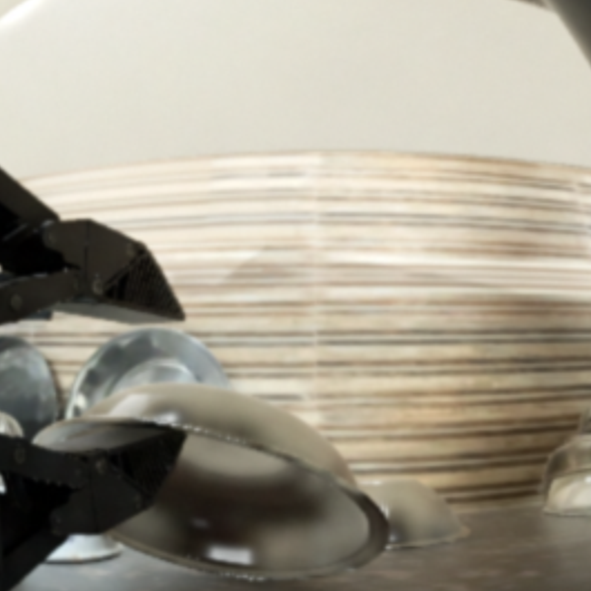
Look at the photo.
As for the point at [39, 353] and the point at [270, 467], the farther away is the point at [39, 353].
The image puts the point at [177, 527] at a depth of 11.1 inches.
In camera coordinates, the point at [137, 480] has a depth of 5.6 inches.
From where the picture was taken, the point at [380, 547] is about 8.5 inches away.
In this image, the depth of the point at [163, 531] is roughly 10.9 inches.
